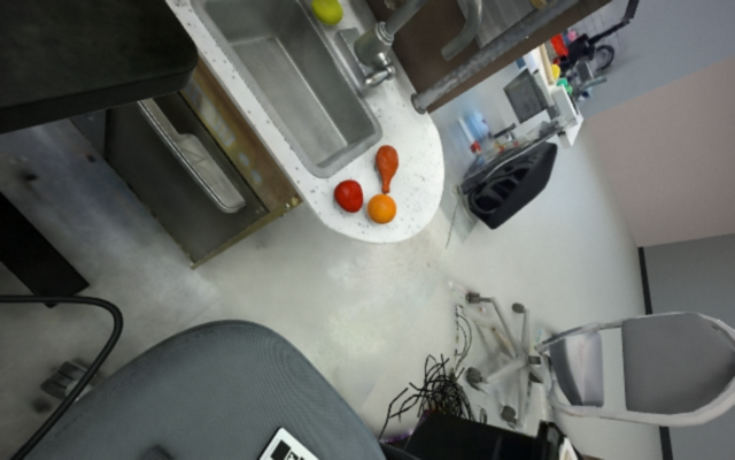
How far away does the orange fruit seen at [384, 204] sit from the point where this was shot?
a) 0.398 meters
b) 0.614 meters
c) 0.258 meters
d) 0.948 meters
a
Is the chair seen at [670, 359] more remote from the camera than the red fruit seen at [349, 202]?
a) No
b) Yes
b
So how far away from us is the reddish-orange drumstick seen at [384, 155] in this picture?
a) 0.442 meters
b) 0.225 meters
a
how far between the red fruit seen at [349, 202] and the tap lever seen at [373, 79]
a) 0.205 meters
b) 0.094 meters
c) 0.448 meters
a
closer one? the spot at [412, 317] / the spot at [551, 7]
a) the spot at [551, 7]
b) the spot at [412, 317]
a
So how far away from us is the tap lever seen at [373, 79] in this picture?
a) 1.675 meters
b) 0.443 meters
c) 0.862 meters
b
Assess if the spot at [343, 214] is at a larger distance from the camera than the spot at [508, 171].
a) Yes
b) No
b
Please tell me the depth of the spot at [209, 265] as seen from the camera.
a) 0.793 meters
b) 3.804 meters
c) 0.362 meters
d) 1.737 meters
a
